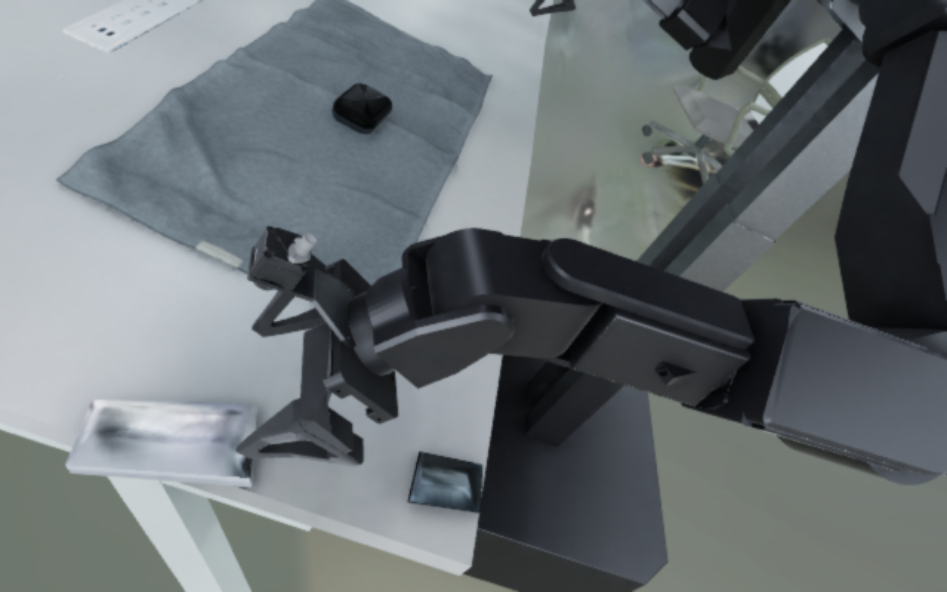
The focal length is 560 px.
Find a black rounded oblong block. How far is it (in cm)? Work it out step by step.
Pixel: (364, 111)
Edge pixels: (339, 96), (384, 120)
Size in the image = √((384 - 339)² + (120 - 96)²) = 51 px
Actual size ≈ 6.8 cm
Distance from the camera = focal length · actual size / size in the image = 560 · 6.8 / 51 = 74.7 cm
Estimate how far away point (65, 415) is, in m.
0.412
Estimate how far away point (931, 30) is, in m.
0.439
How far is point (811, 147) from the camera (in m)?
0.714
